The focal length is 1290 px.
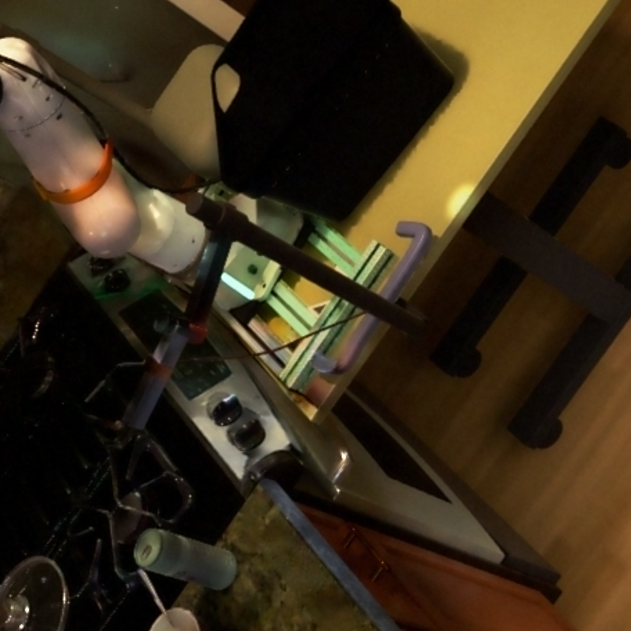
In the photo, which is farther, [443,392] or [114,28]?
[443,392]

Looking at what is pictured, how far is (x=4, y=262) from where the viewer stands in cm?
268.5

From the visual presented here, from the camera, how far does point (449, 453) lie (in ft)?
9.563

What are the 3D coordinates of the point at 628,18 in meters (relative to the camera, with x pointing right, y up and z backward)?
(0.742, 0.702, -3.002)

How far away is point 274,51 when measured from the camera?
2.090 meters

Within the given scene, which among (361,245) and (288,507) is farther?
(361,245)

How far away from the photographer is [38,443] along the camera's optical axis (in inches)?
89.48

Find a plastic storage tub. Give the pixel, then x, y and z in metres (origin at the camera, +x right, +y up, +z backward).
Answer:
(353, 114), at (0.060, 0.320, -2.041)

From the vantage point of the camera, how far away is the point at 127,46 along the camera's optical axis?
273.3 centimetres

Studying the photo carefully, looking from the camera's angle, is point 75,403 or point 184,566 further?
point 75,403

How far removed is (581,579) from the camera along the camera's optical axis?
2.582 m

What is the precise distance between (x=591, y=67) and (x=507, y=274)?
58.9cm

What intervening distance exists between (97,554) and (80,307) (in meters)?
0.549

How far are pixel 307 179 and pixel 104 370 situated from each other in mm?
517

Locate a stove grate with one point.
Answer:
[14, 480]

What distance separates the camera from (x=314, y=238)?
2162 mm

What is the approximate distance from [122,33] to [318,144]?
2.780ft

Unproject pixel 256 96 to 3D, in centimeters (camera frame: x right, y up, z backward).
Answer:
(-9.5, 35.5, -208.2)

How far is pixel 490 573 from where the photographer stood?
2418 mm
